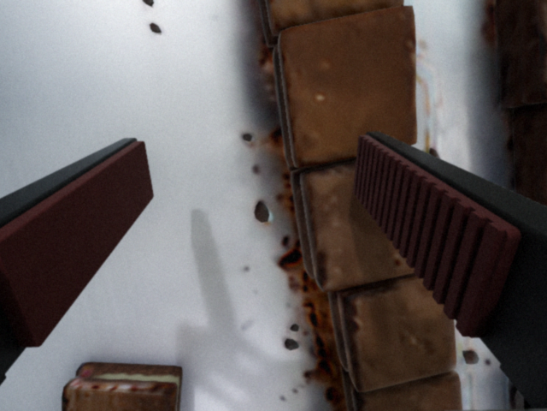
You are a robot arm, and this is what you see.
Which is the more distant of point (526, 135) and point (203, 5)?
Point (526, 135)

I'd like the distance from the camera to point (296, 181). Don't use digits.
One hundred sixty millimetres

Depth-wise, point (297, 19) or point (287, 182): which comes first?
Point (297, 19)

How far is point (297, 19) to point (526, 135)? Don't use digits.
One hundred thirty-six millimetres

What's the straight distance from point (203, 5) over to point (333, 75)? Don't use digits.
Seventy-four millimetres

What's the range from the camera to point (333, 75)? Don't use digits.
One hundred thirty-five millimetres

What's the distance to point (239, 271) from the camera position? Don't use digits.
One hundred seventy-seven millimetres

